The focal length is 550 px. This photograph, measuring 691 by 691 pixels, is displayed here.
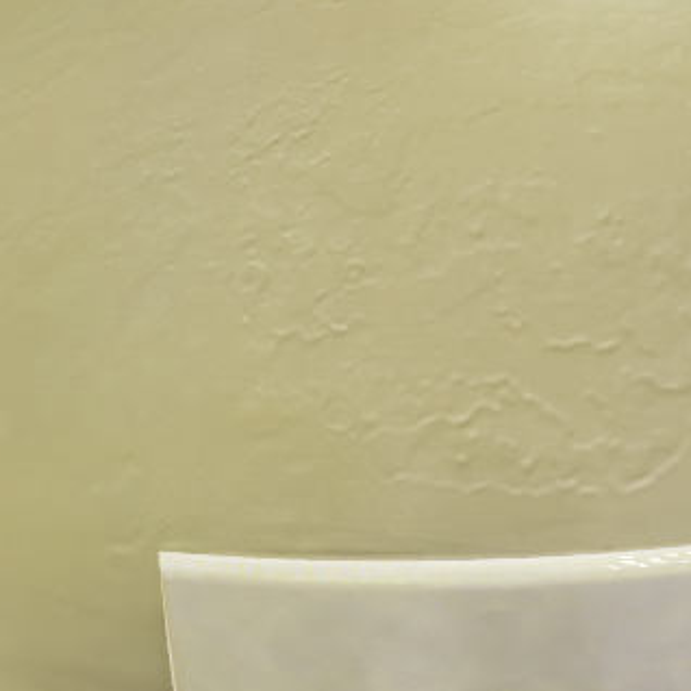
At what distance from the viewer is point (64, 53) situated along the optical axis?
15.0 cm

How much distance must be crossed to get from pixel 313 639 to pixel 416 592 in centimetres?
2.2

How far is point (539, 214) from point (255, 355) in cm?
6.3

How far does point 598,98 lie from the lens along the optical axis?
103 mm

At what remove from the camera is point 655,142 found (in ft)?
0.324

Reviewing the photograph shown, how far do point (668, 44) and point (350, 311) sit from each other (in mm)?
99

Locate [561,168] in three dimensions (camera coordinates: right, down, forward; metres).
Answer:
(0.043, -0.037, 0.102)

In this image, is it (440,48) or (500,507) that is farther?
(440,48)

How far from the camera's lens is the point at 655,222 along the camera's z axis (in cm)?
9.6

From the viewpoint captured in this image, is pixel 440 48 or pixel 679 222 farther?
pixel 440 48

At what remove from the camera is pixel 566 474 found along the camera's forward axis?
9.1cm

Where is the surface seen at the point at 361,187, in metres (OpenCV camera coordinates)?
(0.003, -0.033, 0.112)

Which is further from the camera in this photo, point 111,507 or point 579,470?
point 111,507

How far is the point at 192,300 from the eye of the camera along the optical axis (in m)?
0.116

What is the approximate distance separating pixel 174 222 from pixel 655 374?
10.6cm

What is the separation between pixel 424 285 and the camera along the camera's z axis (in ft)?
0.343

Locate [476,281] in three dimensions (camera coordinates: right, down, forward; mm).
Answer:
(25, -12, 102)

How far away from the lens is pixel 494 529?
3.65 inches

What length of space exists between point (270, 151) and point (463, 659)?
11.2 cm

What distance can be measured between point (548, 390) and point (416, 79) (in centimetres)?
7.4

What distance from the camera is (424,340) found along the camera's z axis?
0.102 meters
